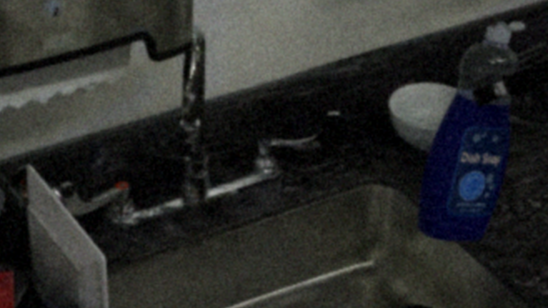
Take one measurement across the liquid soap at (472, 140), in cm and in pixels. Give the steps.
True span ≈ 24.8 cm
Opposite edges: (447, 241), (497, 41)
Apparent span = √((497 - 447)² + (241 - 41)²) = 206 px
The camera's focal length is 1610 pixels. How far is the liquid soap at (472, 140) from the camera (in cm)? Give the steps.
Depth = focal length · true span / apparent span = 1610 · 24.8 / 206 = 193.8 cm
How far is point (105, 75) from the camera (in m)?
1.779
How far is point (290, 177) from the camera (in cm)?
212.7
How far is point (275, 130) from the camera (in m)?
2.158
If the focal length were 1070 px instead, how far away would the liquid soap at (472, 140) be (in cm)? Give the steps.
Depth = focal length · true span / apparent span = 1070 · 24.8 / 206 = 128.8 cm
